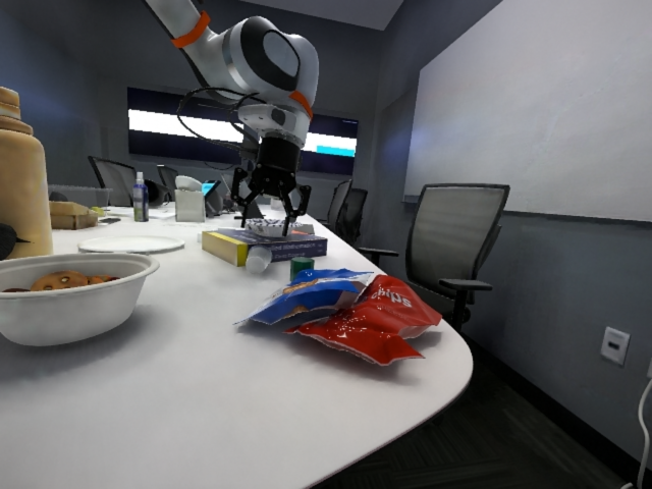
[INFO] camera range to the box-shaped container at (189, 198): 113 cm
[INFO] camera range to the small white cup at (257, 266): 48 cm
[INFO] point-to-point distance the red chips bag at (383, 335)–the blue snack bag at (330, 286): 6 cm
[INFO] the red chips bag at (383, 335) depth: 24 cm
[INFO] distant one of the blue snack bag at (330, 286), the spot at pixel (648, 239): the spot at pixel (648, 239)
[INFO] the spot at pixel (224, 289) depth estimate: 40 cm
[INFO] closest between the spot at pixel (523, 396) and the white plate at (130, 243): the white plate at (130, 243)
